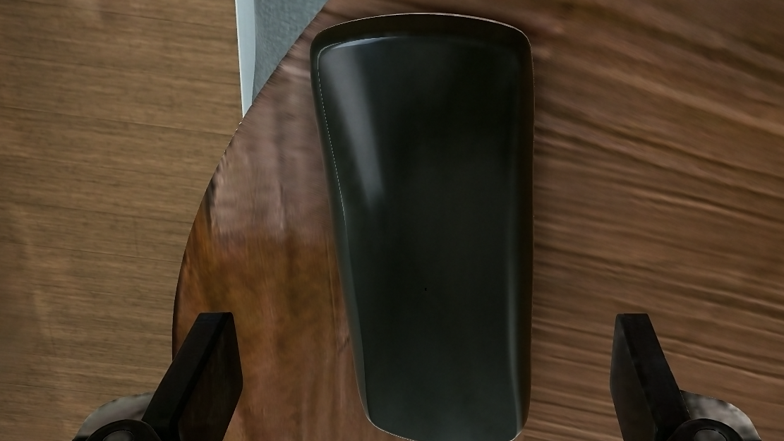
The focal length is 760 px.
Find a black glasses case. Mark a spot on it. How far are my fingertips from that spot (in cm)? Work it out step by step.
Where the fingertips would meet: at (426, 317), depth ≈ 18.4 cm
Black glasses case: at (408, 87), depth ≈ 19.8 cm
Forward = object depth - fingertip depth = 19.8 - 18.4 = 1.4 cm
Right of the fingertips ≈ -0.5 cm
Down from the fingertips ≈ -5.8 cm
Straight-line distance = √(forward² + right² + down²) = √(1.4² + (-0.5)² + (-5.8)²) = 6.0 cm
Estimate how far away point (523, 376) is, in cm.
25.4
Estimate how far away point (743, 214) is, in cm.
24.5
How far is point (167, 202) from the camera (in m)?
1.405
